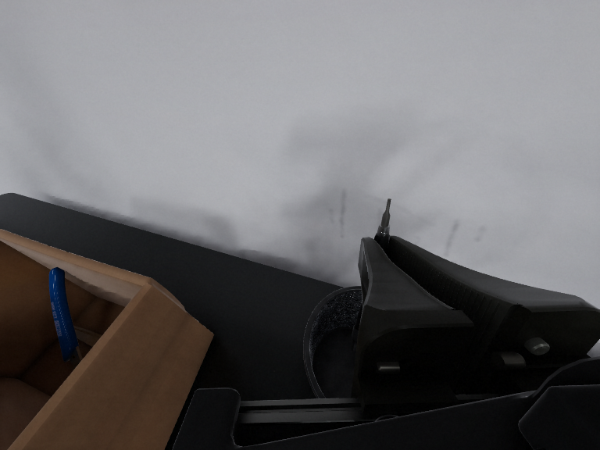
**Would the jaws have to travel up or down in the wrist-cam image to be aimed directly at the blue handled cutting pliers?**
Down

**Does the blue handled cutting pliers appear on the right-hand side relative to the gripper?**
Nope

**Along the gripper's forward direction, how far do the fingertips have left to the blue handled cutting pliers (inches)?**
1.7 inches

